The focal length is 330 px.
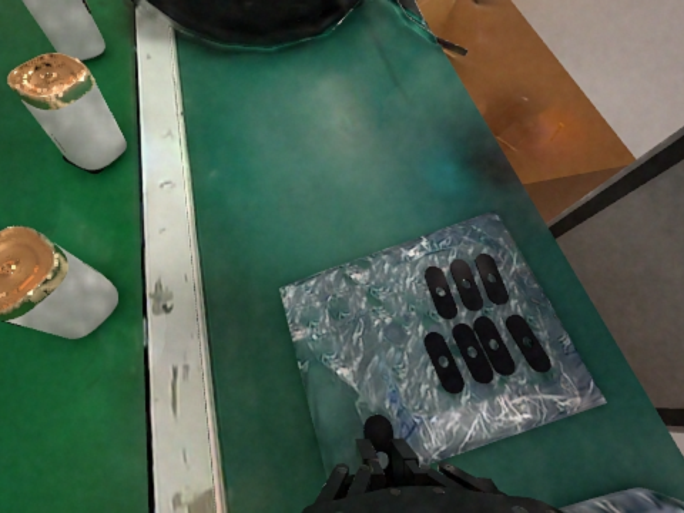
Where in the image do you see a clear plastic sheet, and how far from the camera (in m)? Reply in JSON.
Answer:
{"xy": [371, 327], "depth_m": 0.243}

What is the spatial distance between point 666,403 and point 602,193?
0.199 m

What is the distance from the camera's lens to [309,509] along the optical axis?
4.30 inches

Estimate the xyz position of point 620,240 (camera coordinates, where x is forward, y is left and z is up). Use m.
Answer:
(0.338, -0.254, 0.015)

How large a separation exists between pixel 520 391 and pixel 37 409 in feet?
1.083

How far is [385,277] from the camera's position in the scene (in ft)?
0.855

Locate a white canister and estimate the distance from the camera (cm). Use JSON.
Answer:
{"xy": [3, 287], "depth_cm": 16.0}

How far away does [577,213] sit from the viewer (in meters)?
0.371

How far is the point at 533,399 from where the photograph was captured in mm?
240

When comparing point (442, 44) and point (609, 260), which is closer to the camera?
point (609, 260)

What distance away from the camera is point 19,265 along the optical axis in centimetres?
16.6

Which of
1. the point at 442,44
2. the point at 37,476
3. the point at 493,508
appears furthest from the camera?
the point at 442,44

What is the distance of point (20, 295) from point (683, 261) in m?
0.467

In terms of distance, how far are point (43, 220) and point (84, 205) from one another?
1.35 inches

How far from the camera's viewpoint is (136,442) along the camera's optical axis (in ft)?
0.658

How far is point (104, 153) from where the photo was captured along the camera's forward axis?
0.873 ft

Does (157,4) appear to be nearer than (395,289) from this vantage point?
No

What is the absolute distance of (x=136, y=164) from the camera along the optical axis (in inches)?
11.22

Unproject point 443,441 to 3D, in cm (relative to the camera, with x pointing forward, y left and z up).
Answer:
(22.0, -6.3, -11.9)

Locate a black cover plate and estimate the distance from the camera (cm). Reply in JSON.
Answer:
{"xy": [436, 281], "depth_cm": 26.2}
